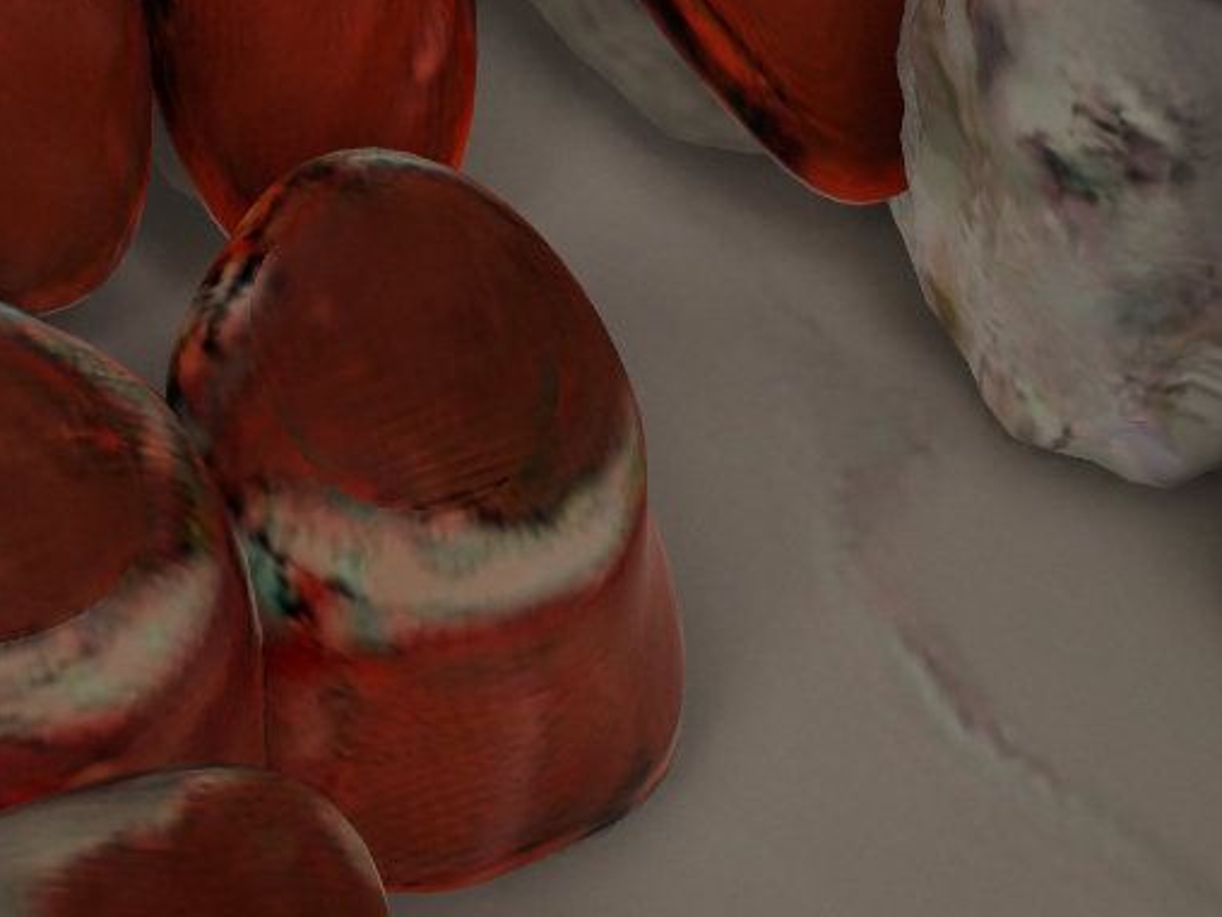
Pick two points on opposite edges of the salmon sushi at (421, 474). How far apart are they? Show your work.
Physical size ≈ 4.8 cm
Opposite edges: (333, 151), (529, 864)
Size in the image = √((529 − 333)² + (864 − 151)²) = 739 px
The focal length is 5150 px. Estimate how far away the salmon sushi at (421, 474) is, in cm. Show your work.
Depth = focal length × physical size ÷ size in the image = 5150 × 4.8 ÷ 739 = 33.5 cm
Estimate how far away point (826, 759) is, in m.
0.35
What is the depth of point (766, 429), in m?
0.37
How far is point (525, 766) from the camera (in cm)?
32.9
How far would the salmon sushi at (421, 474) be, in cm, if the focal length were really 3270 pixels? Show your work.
Depth = focal length × physical size ÷ size in the image = 3270 × 4.8 ÷ 739 = 21.2 cm
